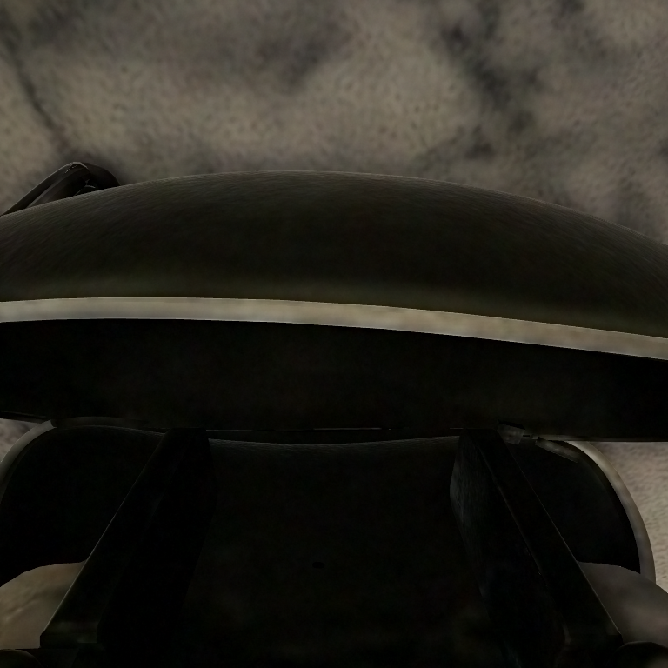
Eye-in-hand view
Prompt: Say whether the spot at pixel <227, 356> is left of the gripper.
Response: Yes

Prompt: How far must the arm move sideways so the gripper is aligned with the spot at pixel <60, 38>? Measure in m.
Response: Left 0.05 m

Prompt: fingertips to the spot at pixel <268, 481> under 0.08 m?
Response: Yes

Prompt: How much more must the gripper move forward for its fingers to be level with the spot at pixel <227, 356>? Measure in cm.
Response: About 2 cm

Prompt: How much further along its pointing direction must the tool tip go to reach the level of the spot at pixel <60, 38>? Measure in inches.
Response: About 1 in

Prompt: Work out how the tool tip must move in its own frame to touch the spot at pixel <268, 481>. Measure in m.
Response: Left 0.02 m, down 0.03 m and forward 0.02 m

